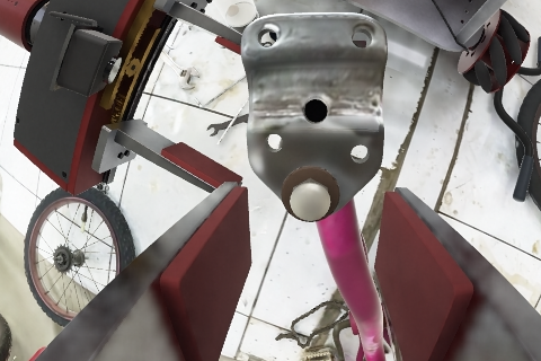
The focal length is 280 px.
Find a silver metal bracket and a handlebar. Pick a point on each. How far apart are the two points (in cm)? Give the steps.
Silver metal bracket: at (304, 63), depth: about 9.0 cm
Handlebar: at (521, 191), depth: about 45.2 cm
Offset in the image plane: about 45.2 cm
Depth offset = 45.2 - 9.0 = 36.2 cm
Distance = sqrt(offset in the image plane^2 + depth offset^2) = sqrt(45.2^2 + 36.2^2) = 57.9 cm
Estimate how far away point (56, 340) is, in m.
0.018
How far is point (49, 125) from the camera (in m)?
0.109
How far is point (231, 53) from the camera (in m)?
0.550
